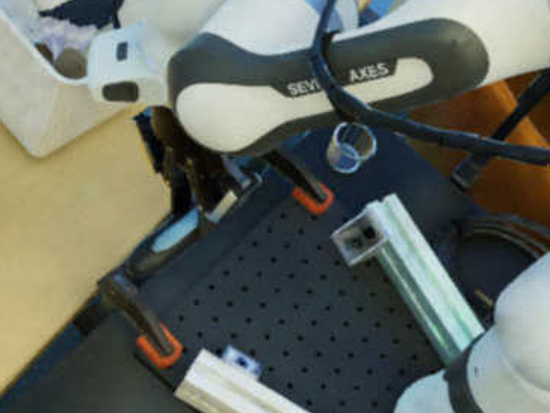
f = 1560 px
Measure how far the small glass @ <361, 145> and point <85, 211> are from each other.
0.32 m.

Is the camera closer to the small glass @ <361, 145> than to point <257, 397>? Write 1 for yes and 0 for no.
0

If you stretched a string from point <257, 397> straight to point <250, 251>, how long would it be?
0.19 m.

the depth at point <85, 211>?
1.64 m.

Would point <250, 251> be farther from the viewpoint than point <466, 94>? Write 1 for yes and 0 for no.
0

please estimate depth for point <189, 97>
1.14 m.

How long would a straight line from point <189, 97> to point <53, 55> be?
0.58 m.

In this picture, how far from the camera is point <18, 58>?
1.54 m.

